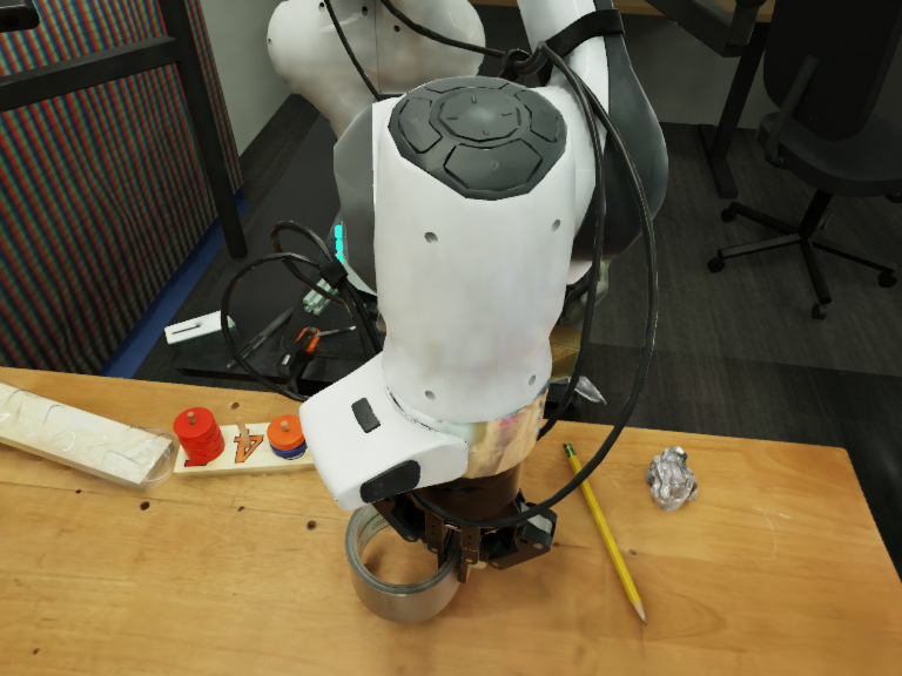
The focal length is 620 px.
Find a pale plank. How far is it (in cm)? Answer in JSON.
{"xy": [145, 465], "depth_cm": 58.4}
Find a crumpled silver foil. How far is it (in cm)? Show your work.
Location: (672, 475)
Edges: (660, 453), (681, 504)
Size in pixels = sqrt((681 - 660)^2 + (504 - 453)^2) = 55 px
Actual size ≈ 5.3 cm
Distance = focal length * actual size / size in pixels = 620 * 5.3 / 55 = 59.7 cm
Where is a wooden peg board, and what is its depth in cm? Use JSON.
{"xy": [249, 455], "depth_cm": 59.8}
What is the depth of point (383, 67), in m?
0.71
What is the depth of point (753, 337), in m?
2.00
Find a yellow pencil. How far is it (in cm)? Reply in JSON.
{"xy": [623, 570], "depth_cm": 52.7}
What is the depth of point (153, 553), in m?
0.54
